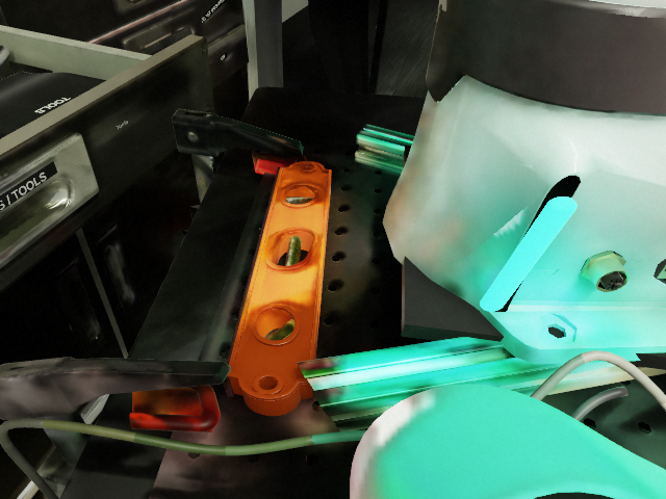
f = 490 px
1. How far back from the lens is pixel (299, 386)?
around 8.5 inches
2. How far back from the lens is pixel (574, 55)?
around 6.5 inches
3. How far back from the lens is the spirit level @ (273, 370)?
around 8.6 inches
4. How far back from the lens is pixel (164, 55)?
around 17.3 inches
